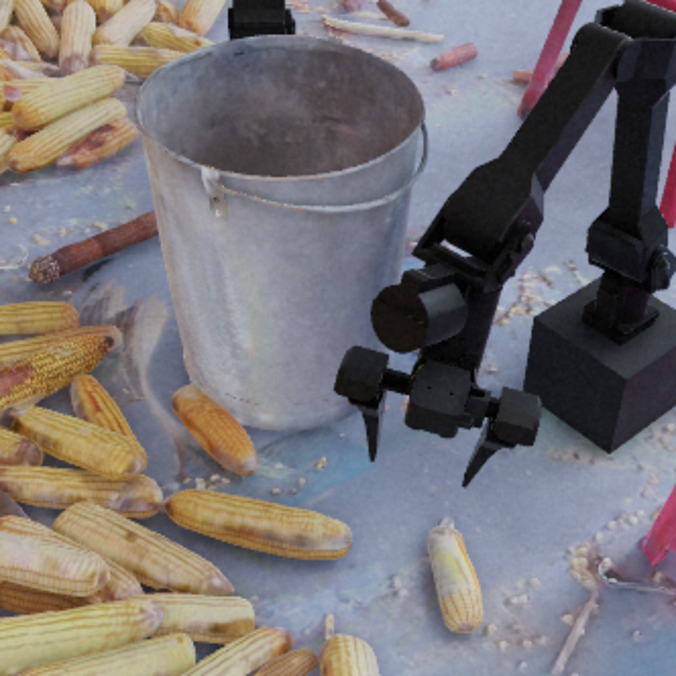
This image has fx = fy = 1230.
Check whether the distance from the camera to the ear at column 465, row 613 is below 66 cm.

no

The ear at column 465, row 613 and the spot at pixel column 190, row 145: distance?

about 63 cm

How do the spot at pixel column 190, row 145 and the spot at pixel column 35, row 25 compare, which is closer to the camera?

the spot at pixel column 190, row 145

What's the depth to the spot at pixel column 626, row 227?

about 127 cm

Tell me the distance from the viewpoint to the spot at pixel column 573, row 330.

about 140 cm

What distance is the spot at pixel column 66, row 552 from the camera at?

about 120 cm

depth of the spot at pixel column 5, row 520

about 128 cm

